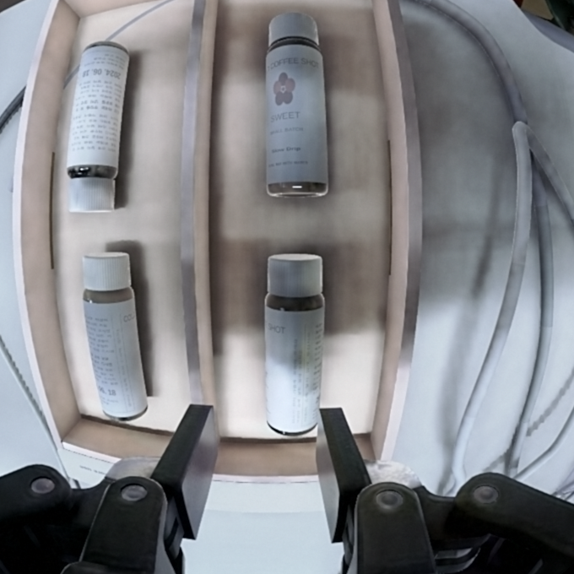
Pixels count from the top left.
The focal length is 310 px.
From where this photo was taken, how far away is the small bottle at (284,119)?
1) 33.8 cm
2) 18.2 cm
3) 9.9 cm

3)

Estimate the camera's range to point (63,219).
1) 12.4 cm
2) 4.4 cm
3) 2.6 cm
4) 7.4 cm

1)

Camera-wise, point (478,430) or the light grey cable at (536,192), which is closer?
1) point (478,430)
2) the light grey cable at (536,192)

2)

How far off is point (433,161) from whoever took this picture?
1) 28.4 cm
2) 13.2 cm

2)

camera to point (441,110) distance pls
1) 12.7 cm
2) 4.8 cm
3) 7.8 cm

1)

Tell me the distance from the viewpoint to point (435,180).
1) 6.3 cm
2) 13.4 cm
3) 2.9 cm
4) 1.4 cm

2)

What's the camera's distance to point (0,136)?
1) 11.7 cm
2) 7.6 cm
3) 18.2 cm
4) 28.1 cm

1)

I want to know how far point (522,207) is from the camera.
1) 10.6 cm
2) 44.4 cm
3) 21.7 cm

1)

